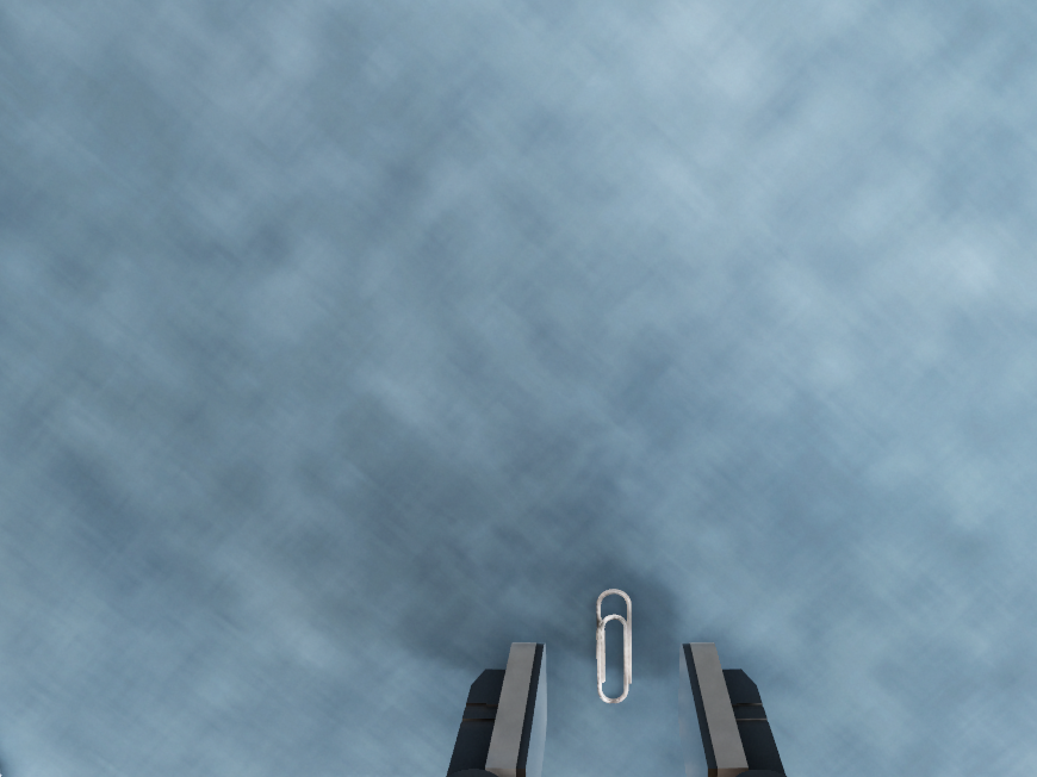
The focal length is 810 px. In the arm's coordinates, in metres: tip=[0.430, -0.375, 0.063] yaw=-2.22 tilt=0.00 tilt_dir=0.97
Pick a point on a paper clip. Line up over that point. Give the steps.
Paper clip: pixel (602, 667)
Going straight down, the gripper lands at: (612, 646)
Offset right in the image: about -0.003 m
Offset up in the image: about -0.005 m
Image right, in the arm's axes = (cos(yaw), sin(yaw)) = (cos(-2.22), sin(-2.22)) = (-0.605, -0.797)
Image up, in the arm's axes = (-sin(yaw), cos(yaw)) = (0.797, -0.605)
Move = offset right * image right + offset up * image up = -0.003 * (-0.605, -0.797) + (-0.005) * (0.797, -0.605) = (-0.002, 0.005) m
Target = tip + move = (0.430, -0.375) + (-0.002, 0.005) = (0.428, -0.370) m
Distance to move = sqrt((-0.002)^2 + 0.005^2) = 0.005 m
Lined up before the move (within 0.02 m)? 0.005 < 0.02, so yes
